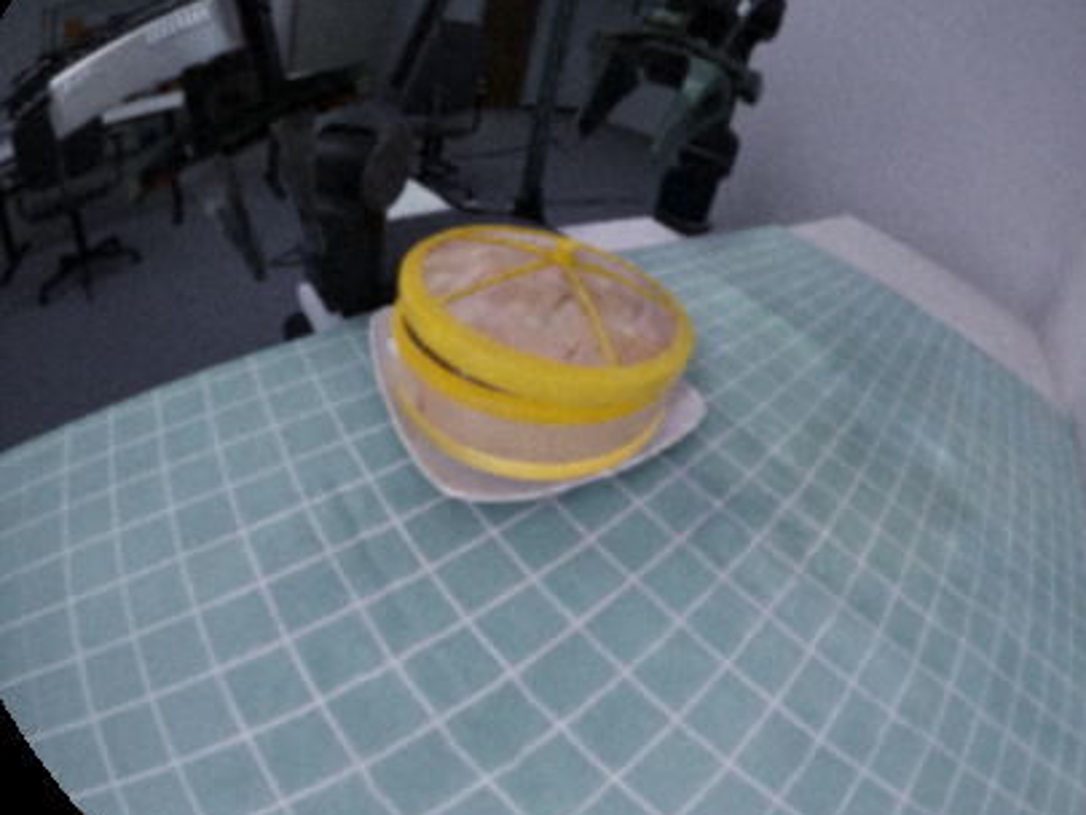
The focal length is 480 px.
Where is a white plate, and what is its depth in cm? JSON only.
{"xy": [449, 475], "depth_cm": 28.4}
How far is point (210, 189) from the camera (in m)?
0.16
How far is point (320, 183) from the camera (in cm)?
34.6
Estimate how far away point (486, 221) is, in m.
0.62
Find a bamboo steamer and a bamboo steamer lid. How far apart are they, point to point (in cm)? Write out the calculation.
Bamboo steamer: at (494, 432), depth: about 27.8 cm
Bamboo steamer lid: at (561, 341), depth: about 27.3 cm
Difference across the image: about 6.8 cm
Depth difference = 27.8 - 27.3 = 0.5 cm
Straight-line distance = sqrt(difference across the image^2 + depth difference^2) = sqrt(6.8^2 + 0.5^2) = 6.8 cm
